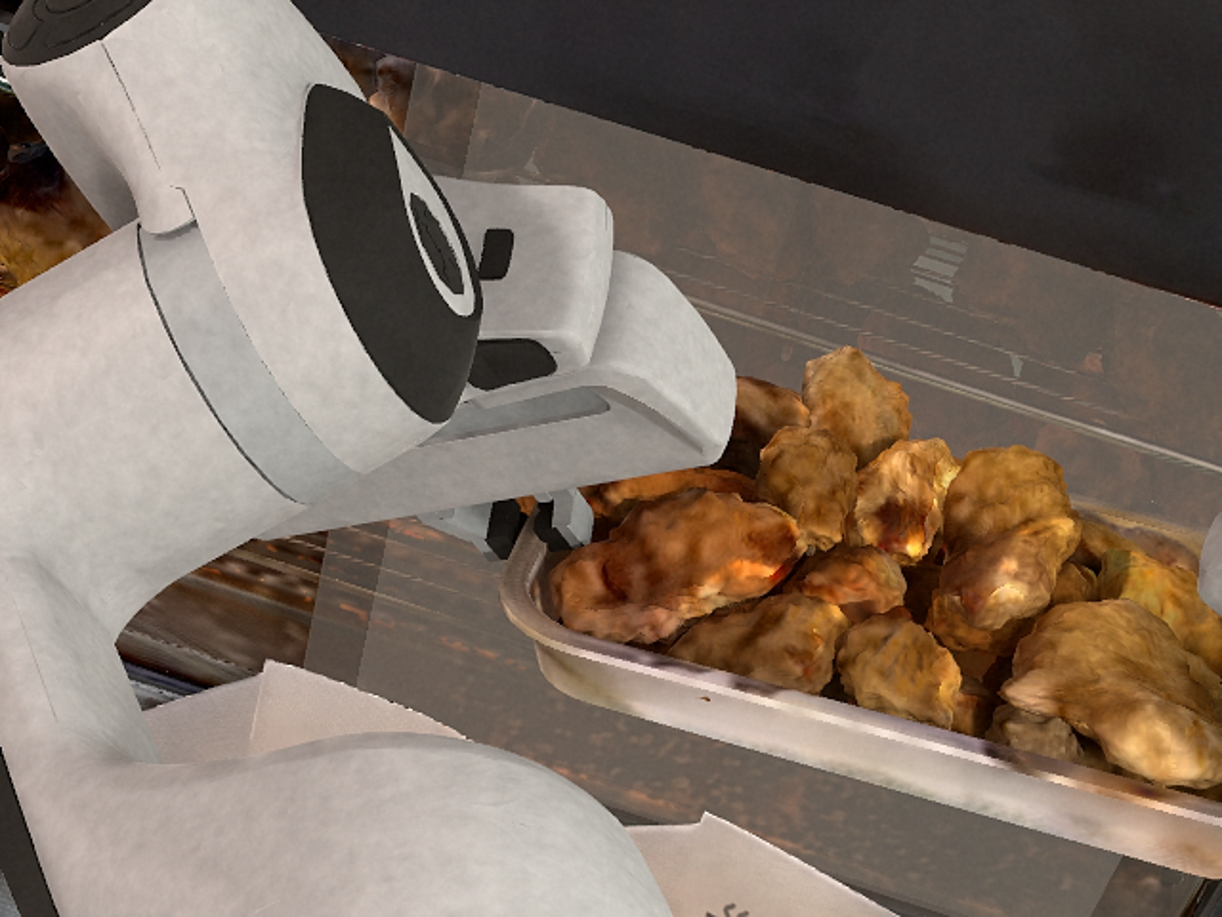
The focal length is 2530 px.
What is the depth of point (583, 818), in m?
0.550
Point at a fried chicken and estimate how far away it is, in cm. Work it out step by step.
Position in the image: (883, 673)
Edge pixels: (834, 644), (961, 677)
Span in pixels = √((961 − 834)² + (677 − 644)²) = 131 px
Actual span ≈ 4.6 cm
Distance = focal length × actual span ÷ span in pixels = 2530 × 4.6 ÷ 131 = 88.8 cm
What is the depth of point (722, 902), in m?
1.234
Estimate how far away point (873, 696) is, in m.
0.868
